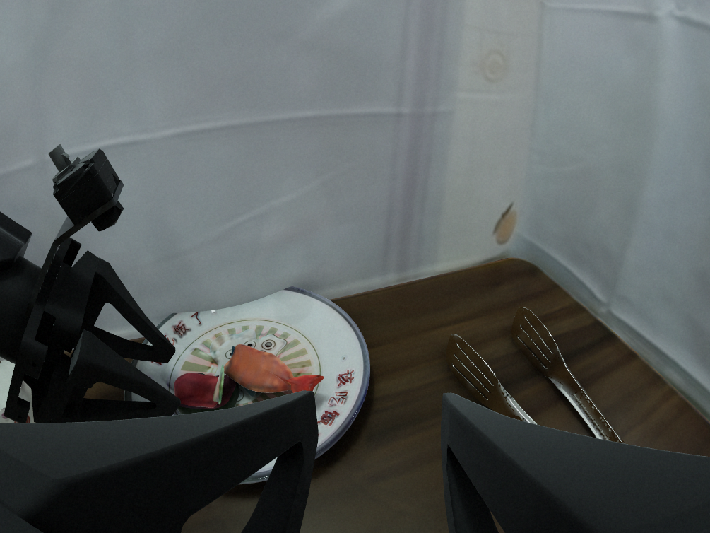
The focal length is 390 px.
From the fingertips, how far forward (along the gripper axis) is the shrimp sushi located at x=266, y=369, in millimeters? 144 millimeters forward.
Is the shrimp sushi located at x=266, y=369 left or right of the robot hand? Easy: left.
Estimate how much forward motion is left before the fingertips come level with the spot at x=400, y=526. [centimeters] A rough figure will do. Approximately 8 centimeters.
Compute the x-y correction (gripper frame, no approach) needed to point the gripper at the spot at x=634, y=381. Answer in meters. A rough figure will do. Move 0.20 meters right and 0.10 meters down.
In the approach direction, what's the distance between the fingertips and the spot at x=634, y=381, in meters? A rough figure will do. Around 0.18 meters forward.
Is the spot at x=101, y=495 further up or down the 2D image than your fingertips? In the 2D image, the spot at x=101, y=495 appears further down.
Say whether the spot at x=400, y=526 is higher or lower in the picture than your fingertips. The spot at x=400, y=526 is lower in the picture.
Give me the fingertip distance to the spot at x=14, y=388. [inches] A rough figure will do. It's 7 inches.
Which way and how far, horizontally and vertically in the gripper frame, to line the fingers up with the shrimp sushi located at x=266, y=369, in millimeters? Shift 87 millimeters left and 60 millimeters down.
